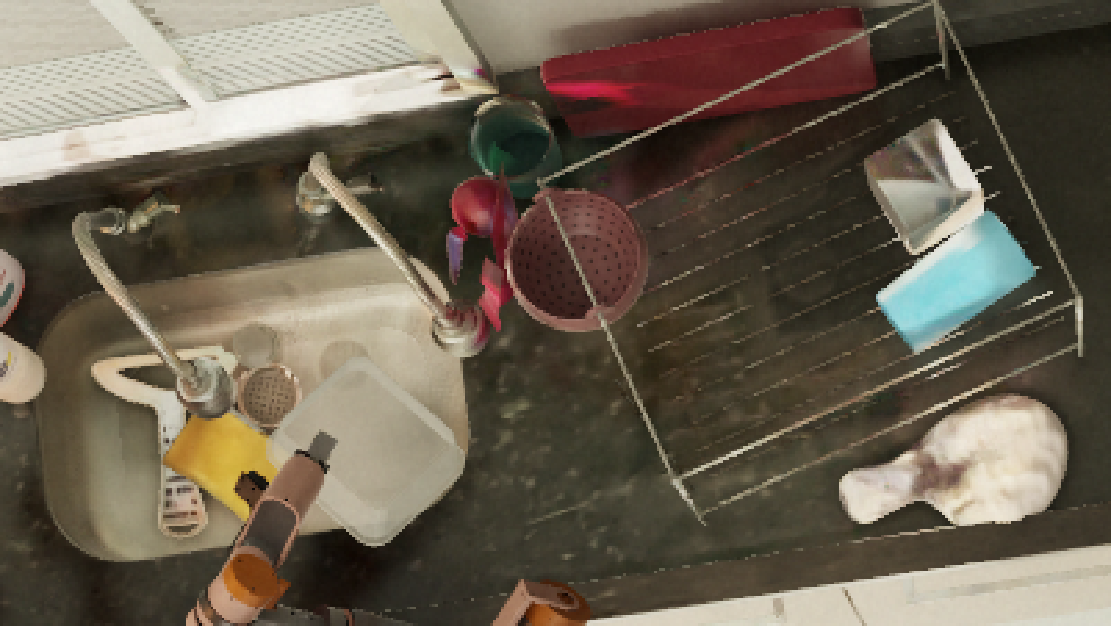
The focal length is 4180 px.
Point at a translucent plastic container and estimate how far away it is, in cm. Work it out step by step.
Location: (372, 452)
Opposite edges: (305, 396), (428, 506)
Apparent span = √((428 - 305)² + (506 - 396)²) = 165 px
Actual span ≈ 17.2 cm
Depth = focal length × actual span / apparent span = 4180 × 17.2 / 165 = 435.7 cm
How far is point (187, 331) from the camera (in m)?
4.622
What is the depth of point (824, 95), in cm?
435.7
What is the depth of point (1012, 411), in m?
4.253
